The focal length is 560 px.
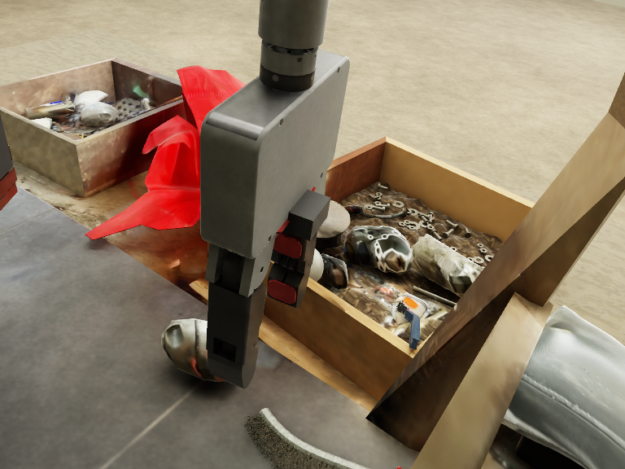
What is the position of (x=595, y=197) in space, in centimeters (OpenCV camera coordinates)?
(18.2, -2.4, 36.1)

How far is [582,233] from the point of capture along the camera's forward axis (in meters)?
0.374

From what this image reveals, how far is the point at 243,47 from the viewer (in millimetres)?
1709

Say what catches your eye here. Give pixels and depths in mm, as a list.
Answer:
- wire brush (268, 419): 611 mm
- small white bottle (413, 307): 765 mm
- mottled grey cylinder (453, 264): 793 mm

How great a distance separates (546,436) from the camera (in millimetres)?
582

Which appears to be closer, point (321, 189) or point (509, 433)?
point (321, 189)

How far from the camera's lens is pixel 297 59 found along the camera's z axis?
40.0cm

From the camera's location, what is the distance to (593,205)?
1.183ft

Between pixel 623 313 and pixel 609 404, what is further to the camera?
pixel 623 313

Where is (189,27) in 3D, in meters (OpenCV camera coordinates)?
(-0.401, -0.673, 1.825)

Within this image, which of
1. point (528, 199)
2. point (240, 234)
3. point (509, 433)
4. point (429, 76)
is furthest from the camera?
point (429, 76)

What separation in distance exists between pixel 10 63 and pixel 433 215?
1.164 m

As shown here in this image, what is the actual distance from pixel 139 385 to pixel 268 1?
0.459m

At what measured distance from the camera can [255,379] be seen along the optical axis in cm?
66.8

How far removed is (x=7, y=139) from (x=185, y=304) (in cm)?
55.1

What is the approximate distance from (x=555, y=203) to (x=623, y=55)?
1958 millimetres

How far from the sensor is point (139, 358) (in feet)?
2.227

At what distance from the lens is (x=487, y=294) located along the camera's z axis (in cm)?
45.6
